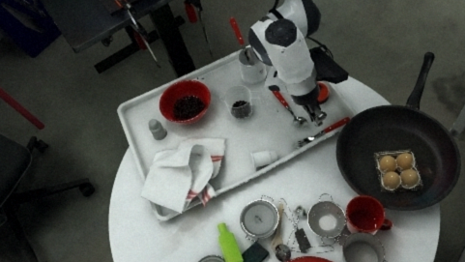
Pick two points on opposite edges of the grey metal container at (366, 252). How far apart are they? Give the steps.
Actual size ≈ 10.5 cm
Edge pixels: (343, 259), (383, 248)
Apparent size = sqrt((383 - 343)^2 + (259 - 248)^2) = 41 px
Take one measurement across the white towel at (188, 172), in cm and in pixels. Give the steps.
Actual size ≈ 18.8 cm
Edge pixels: (150, 165), (214, 177)
Apparent size = sqrt((214 - 150)^2 + (177 - 165)^2) = 65 px
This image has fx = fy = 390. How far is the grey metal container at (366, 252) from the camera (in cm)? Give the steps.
Distance from the camera = focal length * actual size / apparent size = 390 * 10.5 / 41 = 99.9 cm
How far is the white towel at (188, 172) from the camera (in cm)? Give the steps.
Distance from the camera = focal length * actual size / apparent size = 390 * 18.8 / 65 = 112.8 cm
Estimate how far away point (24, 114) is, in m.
2.12
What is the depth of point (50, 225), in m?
1.93
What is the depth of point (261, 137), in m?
1.18
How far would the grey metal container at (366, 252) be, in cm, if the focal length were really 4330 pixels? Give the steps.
Distance from the camera = focal length * actual size / apparent size = 4330 * 10.5 / 41 = 1108.9 cm
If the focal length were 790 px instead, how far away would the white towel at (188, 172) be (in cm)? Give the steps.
Distance from the camera = focal length * actual size / apparent size = 790 * 18.8 / 65 = 228.5 cm
